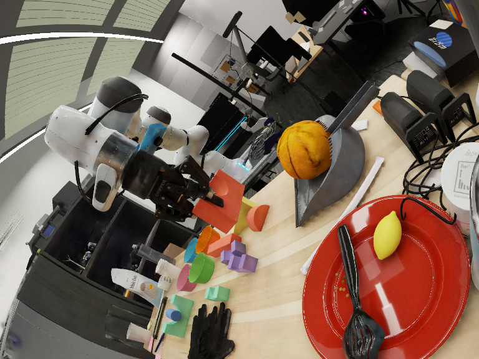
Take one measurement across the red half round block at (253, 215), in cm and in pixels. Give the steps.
Actual size ~ 5.3 cm
Edge pixels: (247, 213), (265, 219)
Size in the image = sqrt((265 - 247)**2 + (219 - 213)**2) = 19 px
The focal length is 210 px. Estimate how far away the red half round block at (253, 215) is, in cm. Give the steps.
Distance = focal length * actual size / size in the image = 210 * 5.3 / 19 = 58.6 cm
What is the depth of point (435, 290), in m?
0.139
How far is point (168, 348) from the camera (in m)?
0.600
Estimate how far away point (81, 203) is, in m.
1.509
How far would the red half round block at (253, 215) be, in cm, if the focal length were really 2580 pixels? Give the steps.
Distance = focal length * actual size / size in the image = 2580 * 5.3 / 19 = 719.7 cm
